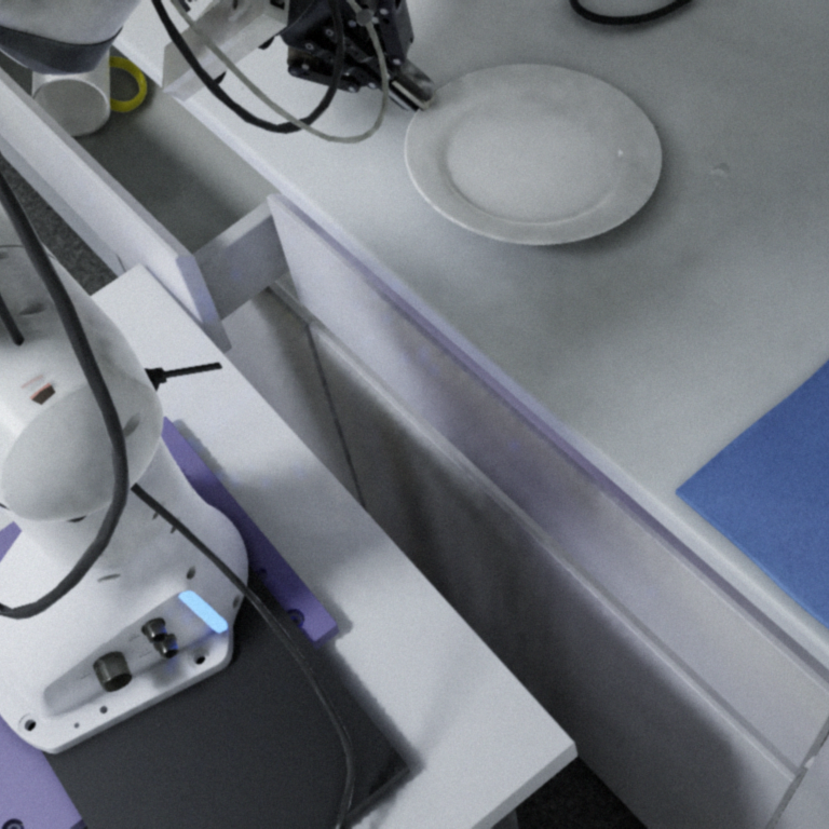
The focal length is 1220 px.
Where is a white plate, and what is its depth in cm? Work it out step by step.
Pixel: (475, 159)
Opposite edges: (405, 154), (661, 154)
Apparent size = 661 − 405 = 256 px
Real size ≈ 18.8 cm
Depth = focal length × real size ÷ apparent size = 1220 × 18.8 ÷ 256 = 89.6 cm
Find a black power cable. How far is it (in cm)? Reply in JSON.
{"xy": [655, 13], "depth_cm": 98.2}
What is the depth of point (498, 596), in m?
1.29
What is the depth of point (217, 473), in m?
1.02
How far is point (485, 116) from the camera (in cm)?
94.8
